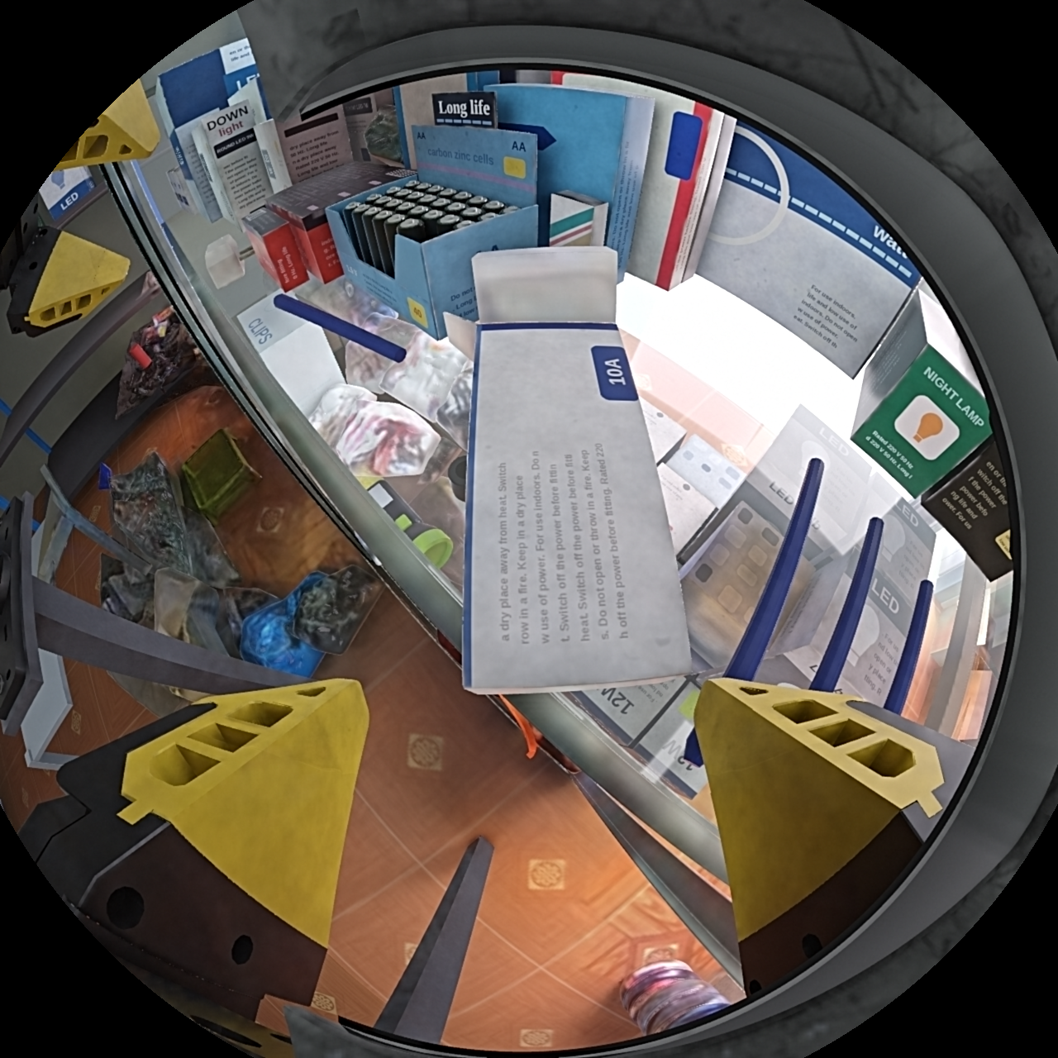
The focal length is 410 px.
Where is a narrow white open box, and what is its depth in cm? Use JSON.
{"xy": [539, 541], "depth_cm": 11.0}
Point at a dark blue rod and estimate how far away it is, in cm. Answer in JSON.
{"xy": [766, 627], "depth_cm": 11.6}
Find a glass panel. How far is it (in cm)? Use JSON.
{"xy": [162, 283], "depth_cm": 24.2}
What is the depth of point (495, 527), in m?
0.111
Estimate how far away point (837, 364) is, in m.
0.188
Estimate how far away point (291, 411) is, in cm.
17.4
